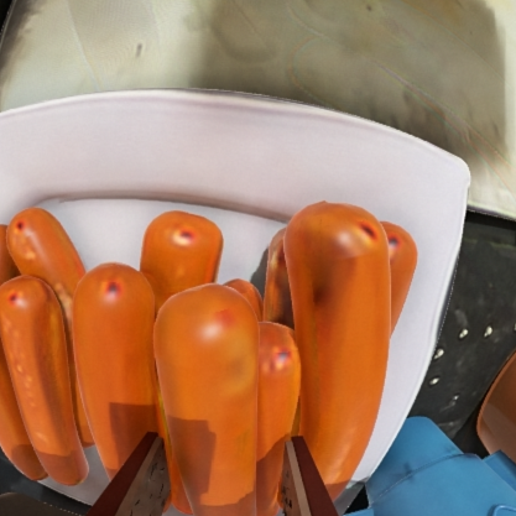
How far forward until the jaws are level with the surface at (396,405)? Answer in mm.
33 millimetres forward.
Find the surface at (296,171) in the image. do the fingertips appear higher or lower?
In the image, the fingertips appear lower than the surface at (296,171).
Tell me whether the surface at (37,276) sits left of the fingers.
Yes
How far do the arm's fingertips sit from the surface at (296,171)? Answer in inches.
Estimated at 3.8 inches.
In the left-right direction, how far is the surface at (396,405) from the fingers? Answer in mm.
Roughly 73 millimetres right for the surface at (396,405).
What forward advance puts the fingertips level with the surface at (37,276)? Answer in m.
Close to 0.013 metres.
